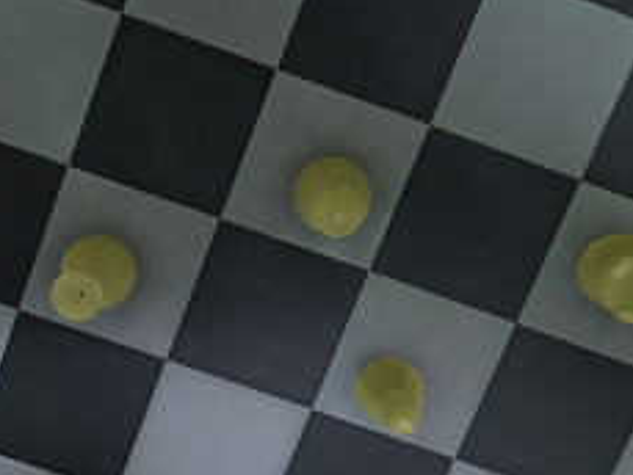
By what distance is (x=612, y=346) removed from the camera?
0.317m

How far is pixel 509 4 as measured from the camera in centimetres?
30.1

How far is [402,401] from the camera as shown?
291 mm

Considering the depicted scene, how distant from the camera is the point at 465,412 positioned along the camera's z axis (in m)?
0.319

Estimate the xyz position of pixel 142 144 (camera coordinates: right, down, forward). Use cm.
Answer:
(-4.0, -2.1, 30.5)

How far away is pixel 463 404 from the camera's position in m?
0.318

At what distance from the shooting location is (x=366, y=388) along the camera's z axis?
0.311m

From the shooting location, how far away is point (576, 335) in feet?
1.037

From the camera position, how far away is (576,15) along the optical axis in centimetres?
30.2

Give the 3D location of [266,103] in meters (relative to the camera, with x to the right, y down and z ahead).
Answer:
(-0.011, -0.030, 0.304)

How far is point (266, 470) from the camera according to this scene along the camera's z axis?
32.0 centimetres

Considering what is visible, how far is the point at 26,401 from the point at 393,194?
0.100 metres

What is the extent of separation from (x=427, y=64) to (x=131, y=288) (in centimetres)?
8.4

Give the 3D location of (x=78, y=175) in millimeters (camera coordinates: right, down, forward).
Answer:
(-55, -14, 305)
